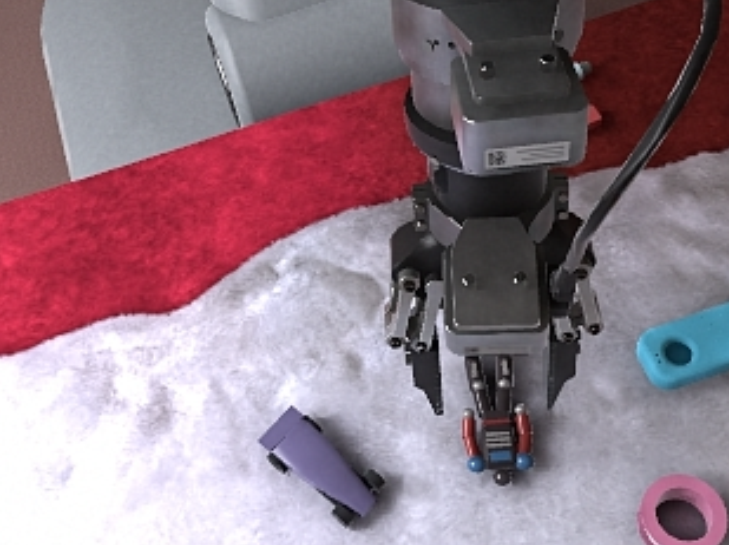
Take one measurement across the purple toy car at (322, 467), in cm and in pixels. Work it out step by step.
True size: about 7.2 cm
Edges: (272, 424), (372, 509)
Size in the image = sqrt((372 - 272)^2 + (509 - 424)^2) = 131 px
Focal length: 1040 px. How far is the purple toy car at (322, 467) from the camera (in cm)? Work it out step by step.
Depth = focal length * true size / size in the image = 1040 * 7.2 / 131 = 57.2 cm
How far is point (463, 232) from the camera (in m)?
0.430
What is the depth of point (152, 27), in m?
1.170
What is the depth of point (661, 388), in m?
0.586
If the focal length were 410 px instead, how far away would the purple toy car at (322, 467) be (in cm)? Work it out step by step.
Depth = focal length * true size / size in the image = 410 * 7.2 / 131 = 22.5 cm
